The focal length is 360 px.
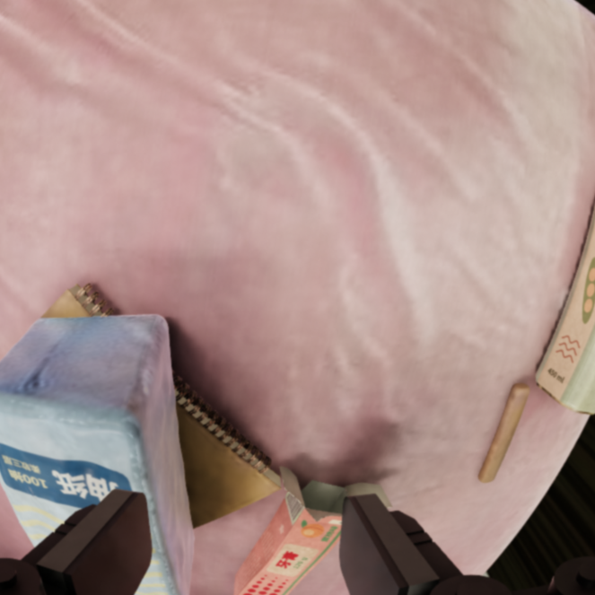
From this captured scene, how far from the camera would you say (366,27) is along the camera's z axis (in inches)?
6.93

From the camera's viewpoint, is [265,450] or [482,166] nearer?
[482,166]

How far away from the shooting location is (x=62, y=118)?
0.172m

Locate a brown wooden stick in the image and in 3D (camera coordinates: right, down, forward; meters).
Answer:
(514,408), at (0.182, 0.092, 0.251)

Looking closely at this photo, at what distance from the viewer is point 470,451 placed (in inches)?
10.86

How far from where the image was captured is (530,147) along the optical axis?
0.676 feet

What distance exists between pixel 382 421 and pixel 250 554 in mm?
193

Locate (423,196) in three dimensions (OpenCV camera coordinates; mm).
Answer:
(79, -62, 210)

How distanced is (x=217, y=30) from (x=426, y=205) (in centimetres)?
16.8

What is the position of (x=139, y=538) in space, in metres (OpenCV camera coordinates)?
(-0.034, 0.055, 0.062)

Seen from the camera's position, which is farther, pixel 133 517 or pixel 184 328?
pixel 184 328

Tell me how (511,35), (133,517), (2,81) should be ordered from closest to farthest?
(133,517) → (2,81) → (511,35)

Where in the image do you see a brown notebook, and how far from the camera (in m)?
(239, 474), 0.240 m

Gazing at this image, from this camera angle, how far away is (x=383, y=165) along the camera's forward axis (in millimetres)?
202

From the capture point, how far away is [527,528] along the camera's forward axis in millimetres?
646

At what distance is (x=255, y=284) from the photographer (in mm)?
215

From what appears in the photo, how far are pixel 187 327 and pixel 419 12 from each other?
260 mm

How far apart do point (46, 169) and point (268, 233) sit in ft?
0.501

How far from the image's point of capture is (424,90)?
19.0cm
